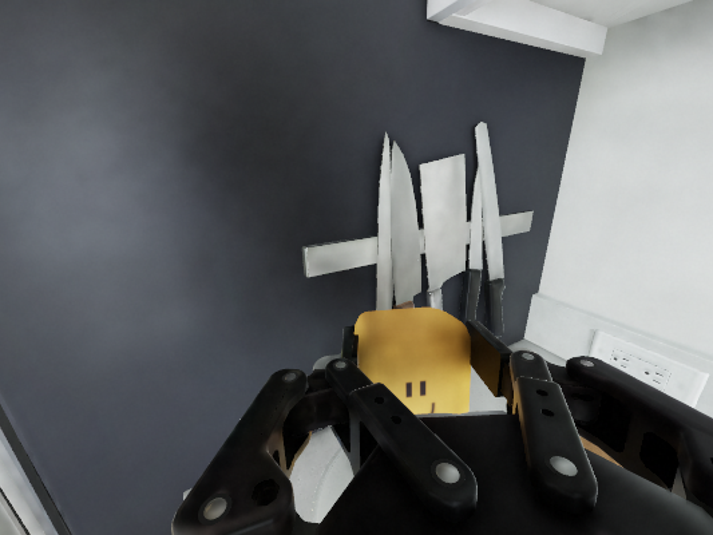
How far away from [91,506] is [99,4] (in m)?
0.45

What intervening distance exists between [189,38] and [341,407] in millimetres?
291

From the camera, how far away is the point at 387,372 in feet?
0.49

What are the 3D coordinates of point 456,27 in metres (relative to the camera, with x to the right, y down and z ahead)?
(0.115, -0.275, 0.337)

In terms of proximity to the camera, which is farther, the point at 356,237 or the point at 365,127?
the point at 356,237

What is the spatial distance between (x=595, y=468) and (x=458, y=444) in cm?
3.1

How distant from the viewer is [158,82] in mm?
230

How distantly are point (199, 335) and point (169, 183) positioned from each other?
0.15 meters

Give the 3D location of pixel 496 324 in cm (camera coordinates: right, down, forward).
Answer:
(24.8, 10.1, 51.8)

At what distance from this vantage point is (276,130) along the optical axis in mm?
279

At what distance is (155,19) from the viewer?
21.9 centimetres

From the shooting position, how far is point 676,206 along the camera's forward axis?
0.41 m

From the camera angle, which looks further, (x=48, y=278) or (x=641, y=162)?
(x=641, y=162)

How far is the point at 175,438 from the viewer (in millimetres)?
319

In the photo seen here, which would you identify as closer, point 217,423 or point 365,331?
point 365,331

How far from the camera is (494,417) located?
88mm

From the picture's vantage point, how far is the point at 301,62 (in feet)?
0.90
